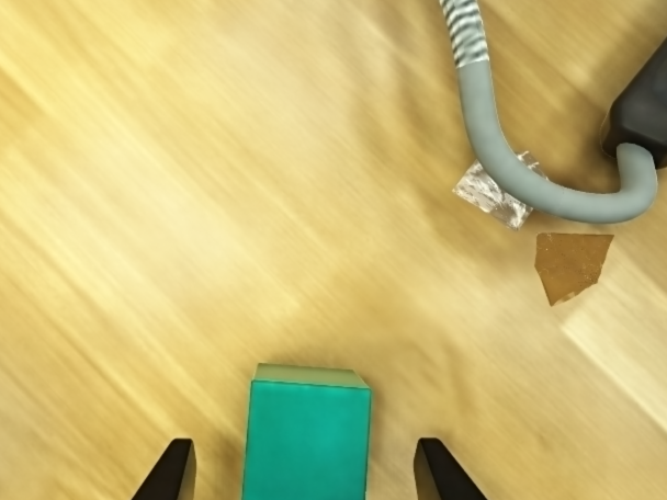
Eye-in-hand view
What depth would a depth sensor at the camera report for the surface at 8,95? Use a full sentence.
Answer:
From where the picture was taken, the surface at 8,95 is about 0.124 m away.
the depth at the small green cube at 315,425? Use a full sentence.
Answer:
The depth at the small green cube at 315,425 is 0.100 m.
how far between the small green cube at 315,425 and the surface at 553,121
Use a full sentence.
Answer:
The vector from the small green cube at 315,425 to the surface at 553,121 has a length of 0.104 m.
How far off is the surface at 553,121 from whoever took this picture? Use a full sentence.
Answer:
The estimated depth of the surface at 553,121 from the camera is 0.140 m.
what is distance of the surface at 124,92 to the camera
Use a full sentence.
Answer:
The range from the camera to the surface at 124,92 is 0.127 m.
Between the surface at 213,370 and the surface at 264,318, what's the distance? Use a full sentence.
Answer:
The surface at 213,370 and the surface at 264,318 are 0.019 m apart.
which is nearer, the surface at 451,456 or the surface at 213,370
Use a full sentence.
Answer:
Comparing the surface at 451,456 and the surface at 213,370, the smaller distance from the camera belongs to the surface at 451,456.
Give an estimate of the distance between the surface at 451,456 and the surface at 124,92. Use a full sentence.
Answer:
Taking depth into account, the surface at 451,456 and the surface at 124,92 are 0.120 m apart.
